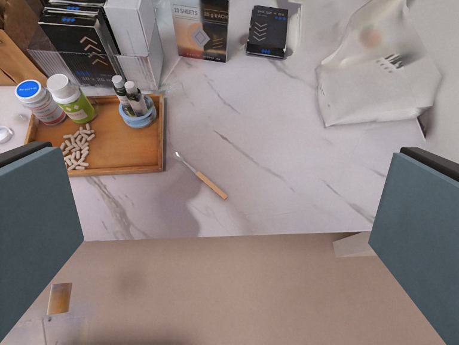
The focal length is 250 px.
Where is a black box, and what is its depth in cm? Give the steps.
Pixel: (264, 29)
Opposite edges: (249, 29), (286, 34)
Apparent span = sqrt((286 - 249)^2 + (34 - 29)^2) = 37 px
Actual span ≈ 10.2 cm
Depth = focal length * actual span / apparent span = 250 * 10.2 / 37 = 68.9 cm
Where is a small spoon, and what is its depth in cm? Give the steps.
Pixel: (179, 156)
Opposite edges: (173, 153), (226, 198)
Apparent span = sqrt((226 - 173)^2 + (198 - 153)^2) = 70 px
Actual span ≈ 15.5 cm
Depth = focal length * actual span / apparent span = 250 * 15.5 / 70 = 55.4 cm
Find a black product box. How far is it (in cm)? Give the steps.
Pixel: (72, 38)
Opposite edges: (74, 52), (77, 17)
Apparent span = sqrt((77 - 74)^2 + (52 - 17)^2) = 35 px
Actual span ≈ 7.1 cm
Depth = focal length * actual span / apparent span = 250 * 7.1 / 35 = 50.7 cm
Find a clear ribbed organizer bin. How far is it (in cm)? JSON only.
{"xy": [140, 66], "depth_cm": 55.8}
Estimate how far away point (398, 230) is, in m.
0.06
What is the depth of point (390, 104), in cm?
57.0
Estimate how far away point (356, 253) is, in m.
1.03
